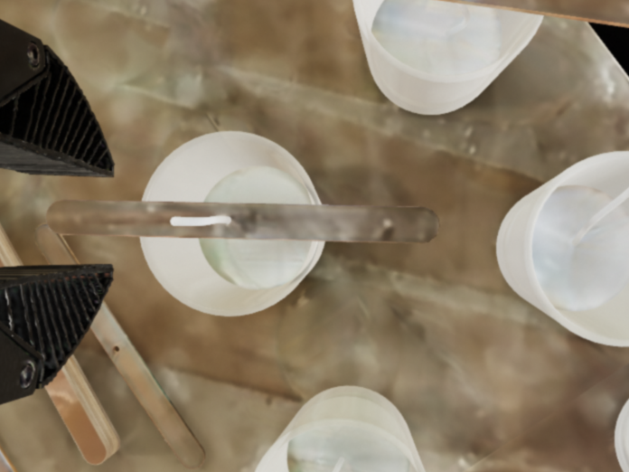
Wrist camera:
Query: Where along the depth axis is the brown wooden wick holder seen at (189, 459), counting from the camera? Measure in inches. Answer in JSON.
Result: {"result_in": 10.6}
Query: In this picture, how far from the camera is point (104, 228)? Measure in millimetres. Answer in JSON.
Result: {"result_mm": 200}
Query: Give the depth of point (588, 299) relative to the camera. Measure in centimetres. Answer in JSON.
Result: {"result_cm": 23.4}
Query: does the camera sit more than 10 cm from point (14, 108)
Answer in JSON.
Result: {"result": true}
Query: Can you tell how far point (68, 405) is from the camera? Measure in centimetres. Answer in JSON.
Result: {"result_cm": 26.2}
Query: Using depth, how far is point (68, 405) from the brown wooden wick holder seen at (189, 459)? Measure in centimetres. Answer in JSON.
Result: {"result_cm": 5.3}
